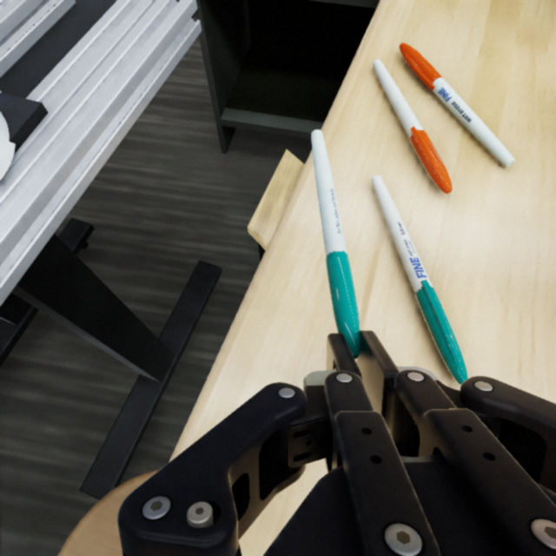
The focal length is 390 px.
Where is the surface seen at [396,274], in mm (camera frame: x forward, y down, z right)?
(232, -2, 71)

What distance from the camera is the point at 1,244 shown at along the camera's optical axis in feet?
0.976

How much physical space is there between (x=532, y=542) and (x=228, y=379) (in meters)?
0.159

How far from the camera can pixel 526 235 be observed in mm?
243

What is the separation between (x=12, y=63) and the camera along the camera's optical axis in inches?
17.54

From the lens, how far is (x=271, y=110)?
1.391 meters

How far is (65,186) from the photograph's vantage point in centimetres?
35.3

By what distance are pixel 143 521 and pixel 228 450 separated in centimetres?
2.3

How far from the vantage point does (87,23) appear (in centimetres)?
48.2

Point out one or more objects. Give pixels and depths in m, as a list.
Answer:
- marker (491, 145): 0.266 m

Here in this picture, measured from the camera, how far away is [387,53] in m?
0.321

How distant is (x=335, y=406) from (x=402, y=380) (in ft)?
0.086

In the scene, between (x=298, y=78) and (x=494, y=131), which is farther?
(x=298, y=78)

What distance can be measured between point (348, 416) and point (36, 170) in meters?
0.359

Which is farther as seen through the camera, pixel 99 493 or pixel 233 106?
pixel 233 106

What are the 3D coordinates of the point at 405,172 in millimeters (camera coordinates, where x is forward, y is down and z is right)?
(266, -73, 88)

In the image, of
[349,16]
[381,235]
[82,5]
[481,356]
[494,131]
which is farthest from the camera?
[349,16]

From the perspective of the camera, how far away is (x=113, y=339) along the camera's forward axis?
733 mm
